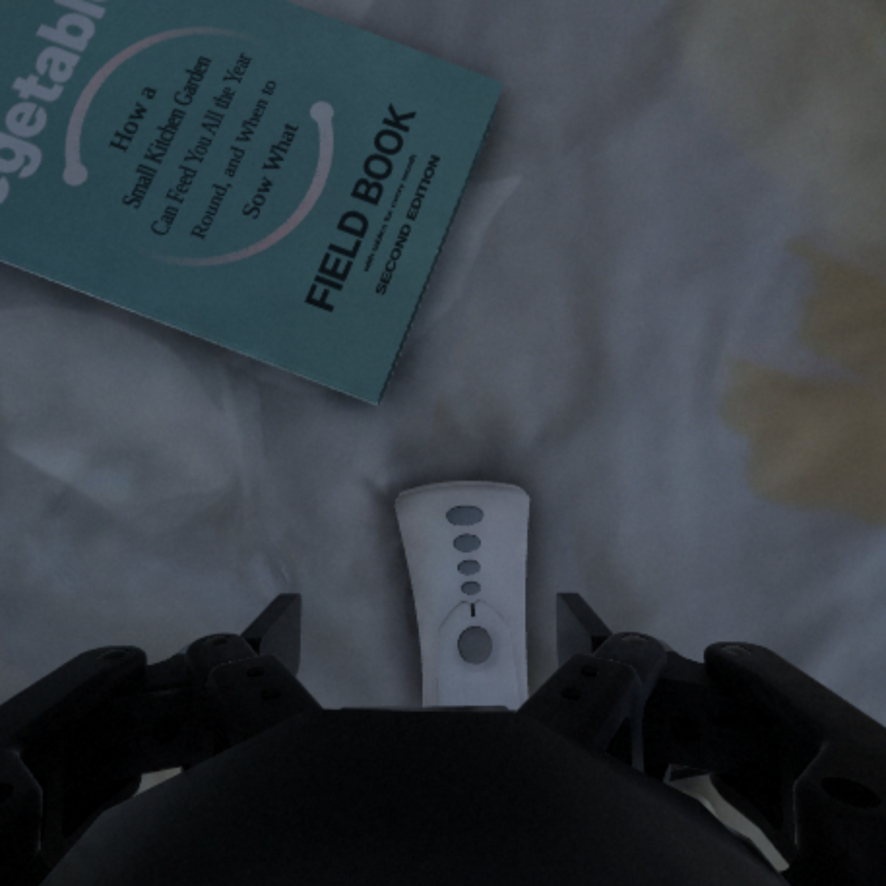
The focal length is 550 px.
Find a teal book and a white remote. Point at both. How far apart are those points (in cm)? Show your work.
Teal book: pixel (320, 194), depth ≈ 24.6 cm
White remote: pixel (444, 561), depth ≈ 23.3 cm
Difference across the image ≈ 16.8 cm
Depth difference = 24.6 - 23.3 = 1.3 cm
Total distance = √(difference across the image² + depth difference²) = √(16.8² + 1.3²) = 16.9 cm
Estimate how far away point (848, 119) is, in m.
0.273
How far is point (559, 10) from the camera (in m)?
0.284
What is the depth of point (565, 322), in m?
0.270
